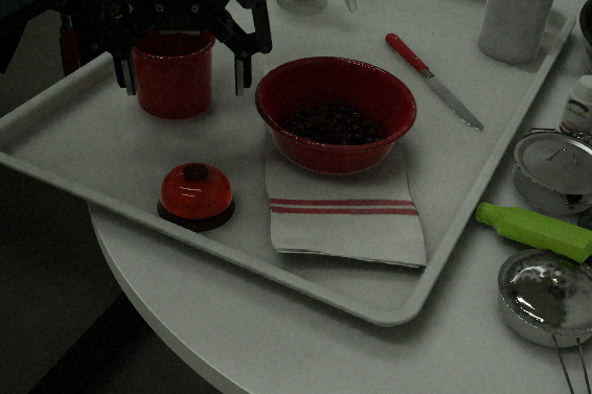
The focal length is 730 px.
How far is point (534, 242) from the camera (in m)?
0.679
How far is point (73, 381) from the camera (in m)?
1.307
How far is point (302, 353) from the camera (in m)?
0.593
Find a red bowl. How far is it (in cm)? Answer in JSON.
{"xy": [350, 85], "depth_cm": 80.1}
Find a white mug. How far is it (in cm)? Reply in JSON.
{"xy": [516, 26], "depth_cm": 90.9}
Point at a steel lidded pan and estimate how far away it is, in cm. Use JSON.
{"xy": [539, 334], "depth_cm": 61.5}
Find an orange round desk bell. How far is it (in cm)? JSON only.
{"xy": [204, 189], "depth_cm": 65.4}
